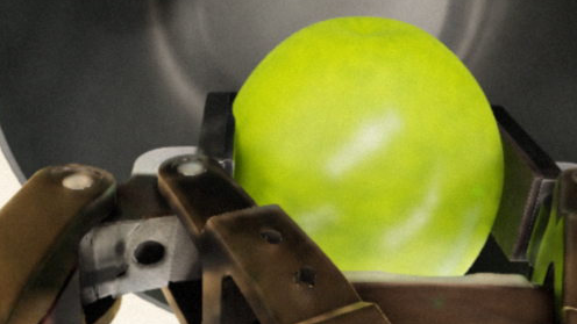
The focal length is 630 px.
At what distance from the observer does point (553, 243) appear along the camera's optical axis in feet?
0.333

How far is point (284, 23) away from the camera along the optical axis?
197mm

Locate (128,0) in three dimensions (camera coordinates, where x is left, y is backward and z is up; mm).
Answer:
(48, -190, 48)

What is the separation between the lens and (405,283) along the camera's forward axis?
8.9 cm

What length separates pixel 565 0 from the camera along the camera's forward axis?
186 mm

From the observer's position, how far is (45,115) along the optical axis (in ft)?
0.534

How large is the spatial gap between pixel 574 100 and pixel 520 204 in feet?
0.243

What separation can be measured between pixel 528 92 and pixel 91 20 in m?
0.135

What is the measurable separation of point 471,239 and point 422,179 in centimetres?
2.0

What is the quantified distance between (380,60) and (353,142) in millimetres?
17

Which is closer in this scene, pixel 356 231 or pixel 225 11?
pixel 356 231

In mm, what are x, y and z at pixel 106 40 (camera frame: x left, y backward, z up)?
(53, -186, 36)

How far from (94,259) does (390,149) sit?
5.5 centimetres

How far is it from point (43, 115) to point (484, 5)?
138 mm

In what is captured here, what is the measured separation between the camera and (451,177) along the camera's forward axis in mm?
119

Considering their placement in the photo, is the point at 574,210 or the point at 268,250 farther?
the point at 574,210

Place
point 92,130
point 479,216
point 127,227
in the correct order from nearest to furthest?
point 127,227
point 479,216
point 92,130

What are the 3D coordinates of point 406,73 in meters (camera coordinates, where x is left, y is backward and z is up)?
(-0.022, -0.121, 0.017)

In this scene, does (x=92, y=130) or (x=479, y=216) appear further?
(x=92, y=130)

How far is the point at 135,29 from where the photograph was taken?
195mm

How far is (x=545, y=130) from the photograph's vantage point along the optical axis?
195mm

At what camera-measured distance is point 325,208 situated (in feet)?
0.388

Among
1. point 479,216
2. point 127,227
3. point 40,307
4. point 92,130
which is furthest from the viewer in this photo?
point 92,130
